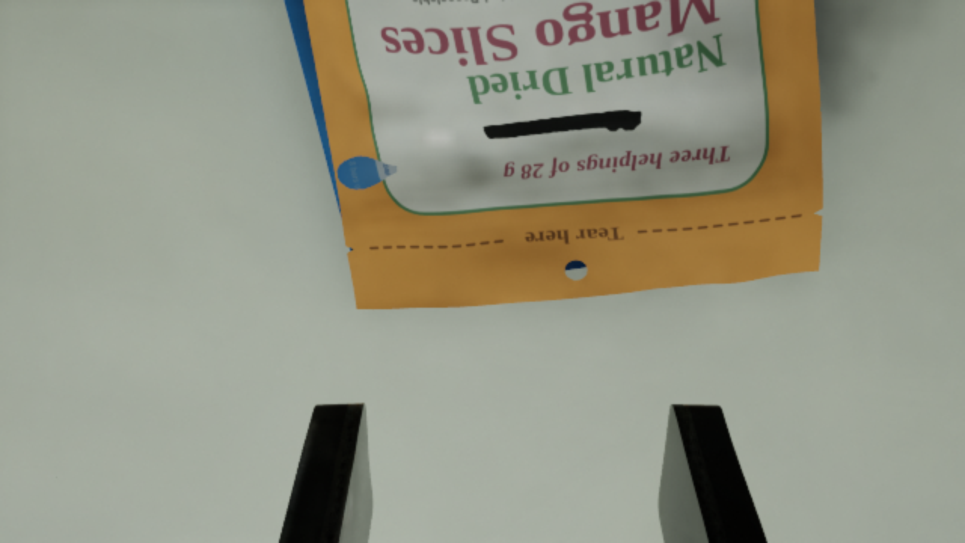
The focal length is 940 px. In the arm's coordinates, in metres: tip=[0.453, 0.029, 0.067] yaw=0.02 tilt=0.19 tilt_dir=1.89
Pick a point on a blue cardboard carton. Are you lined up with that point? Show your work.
Blue cardboard carton: at (311, 83)
Going straight down, the gripper lands at: (527, 173)
Gap right in the picture ≈ -0.066 m
Gap up in the picture ≈ 0.025 m
Picture right, in the arm's axes = (cos(yaw), sin(yaw)) = (cos(0.02), sin(0.02)) = (1.000, 0.020)
Picture up, in the arm's axes = (-sin(yaw), cos(yaw)) = (-0.020, 1.000)
Move = gap right × picture right + gap up × picture up = -0.066 × (1.000, 0.020) + 0.025 × (-0.020, 1.000) = (-0.067, 0.024) m
New position = tip + move = (0.453, 0.029) + (-0.067, 0.024) = (0.386, 0.053) m
Distance to move = √((-0.067)² + 0.024²) = 0.071 m
Lined up (within 0.02 m)? 0.071 ≥ 0.02, so no
